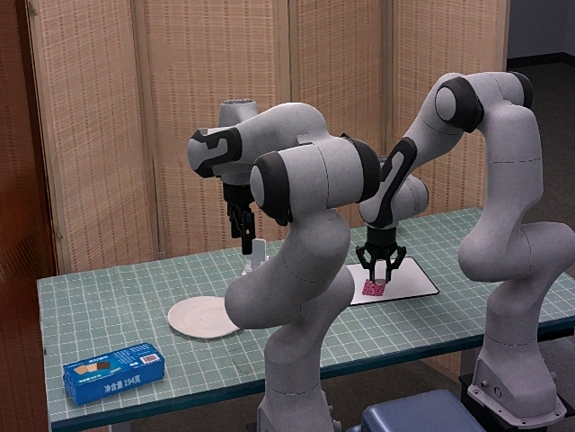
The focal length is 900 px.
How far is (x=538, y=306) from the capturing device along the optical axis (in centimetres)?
187.7

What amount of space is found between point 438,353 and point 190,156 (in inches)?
31.65

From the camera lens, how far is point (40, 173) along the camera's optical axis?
245.3 centimetres

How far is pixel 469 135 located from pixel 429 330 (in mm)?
847

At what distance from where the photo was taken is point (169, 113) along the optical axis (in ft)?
9.223

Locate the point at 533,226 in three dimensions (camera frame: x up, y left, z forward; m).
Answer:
(-0.021, -0.505, 1.851)

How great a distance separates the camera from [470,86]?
1816 mm

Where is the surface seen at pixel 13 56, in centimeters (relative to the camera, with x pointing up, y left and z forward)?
(41.5, 71.4, 234.2)

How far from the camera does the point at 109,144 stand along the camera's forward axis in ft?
8.807

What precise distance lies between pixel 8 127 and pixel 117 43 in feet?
1.383

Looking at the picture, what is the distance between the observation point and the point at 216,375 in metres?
2.068

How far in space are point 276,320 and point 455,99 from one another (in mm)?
577

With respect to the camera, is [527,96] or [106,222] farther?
[106,222]

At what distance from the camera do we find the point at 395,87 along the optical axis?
303.7 centimetres

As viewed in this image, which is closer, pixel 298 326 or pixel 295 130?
pixel 295 130

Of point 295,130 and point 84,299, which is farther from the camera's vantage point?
point 84,299

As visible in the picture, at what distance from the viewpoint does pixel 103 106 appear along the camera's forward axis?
103.46 inches
